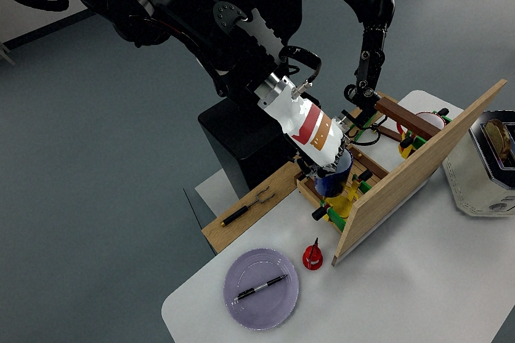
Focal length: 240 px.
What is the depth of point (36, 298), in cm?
141.7
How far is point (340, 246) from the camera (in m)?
0.513
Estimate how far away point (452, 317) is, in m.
0.583
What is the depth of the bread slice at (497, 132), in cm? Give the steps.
True size ≈ 9.5 cm
Opposite edges: (491, 120), (508, 153)
Apparent size = √((508 − 491)² + (153 − 120)²) = 37 px
Distance from the camera = focal length × true size ÷ apparent size = 240 × 9.5 ÷ 37 = 61.6 cm
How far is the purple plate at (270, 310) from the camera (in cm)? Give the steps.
True size ≈ 19.7 cm
Opposite edges: (223, 289), (298, 289)
Apparent size = 298 − 223 = 75 px
Distance from the camera = focal length × true size ÷ apparent size = 240 × 19.7 ÷ 75 = 63.0 cm
